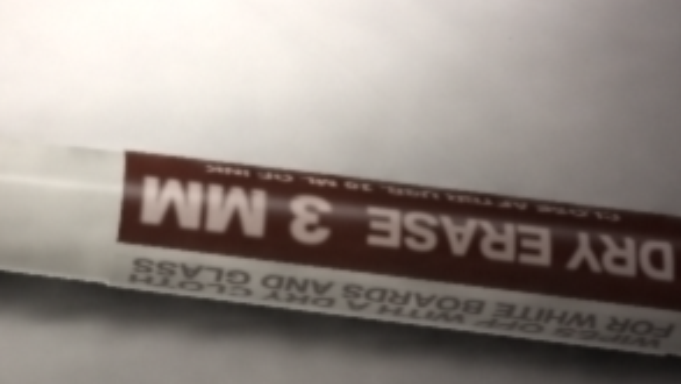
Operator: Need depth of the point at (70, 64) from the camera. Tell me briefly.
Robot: 19.1 cm or so.
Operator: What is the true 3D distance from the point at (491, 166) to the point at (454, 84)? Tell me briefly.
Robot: 2.2 cm
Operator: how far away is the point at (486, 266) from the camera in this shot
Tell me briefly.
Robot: Approximately 15.0 cm.
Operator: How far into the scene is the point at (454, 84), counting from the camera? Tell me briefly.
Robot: Depth: 21.3 cm.
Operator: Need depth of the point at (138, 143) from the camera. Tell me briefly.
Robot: Estimated at 17.9 cm.
